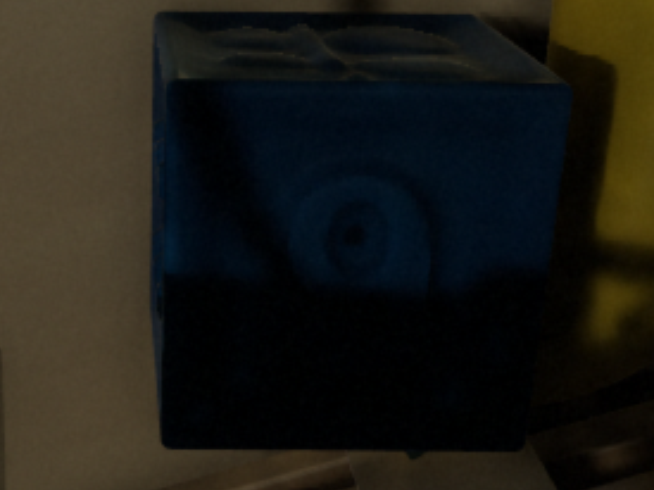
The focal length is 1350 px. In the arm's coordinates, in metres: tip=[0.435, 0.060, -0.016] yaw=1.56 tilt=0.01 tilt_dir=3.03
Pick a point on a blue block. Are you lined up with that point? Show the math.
Blue block: at (310, 212)
Going straight down, the gripper lands at: (330, 312)
Offset right in the picture ~ -0.004 m
Offset up in the picture ~ 0.016 m
Picture right, in the arm's axes = (cos(yaw), sin(yaw)) = (cos(1.56), sin(1.56)) = (0.011, 1.000)
Picture up, in the arm's axes = (-sin(yaw), cos(yaw)) = (-1.000, 0.011)
Move = offset right * picture right + offset up * picture up = -0.004 * (0.011, 1.000) + 0.016 * (-1.000, 0.011) = (-0.016, -0.004) m
Goal = tip + move = (0.435, 0.060) + (-0.016, -0.004) = (0.419, 0.056) m
Distance to move = sqrt((-0.016)**2 + (-0.004)**2) = 0.016 m
Lined up (within 0.02 m)? 0.016 < 0.02, so yes
